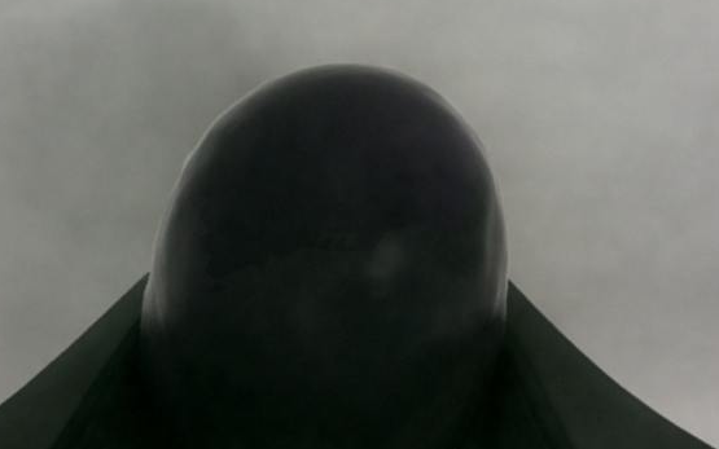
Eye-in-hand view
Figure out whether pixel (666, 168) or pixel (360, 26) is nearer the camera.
Pixel (360, 26)
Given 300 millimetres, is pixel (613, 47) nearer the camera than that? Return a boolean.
True
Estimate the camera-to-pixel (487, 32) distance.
About 138 millimetres
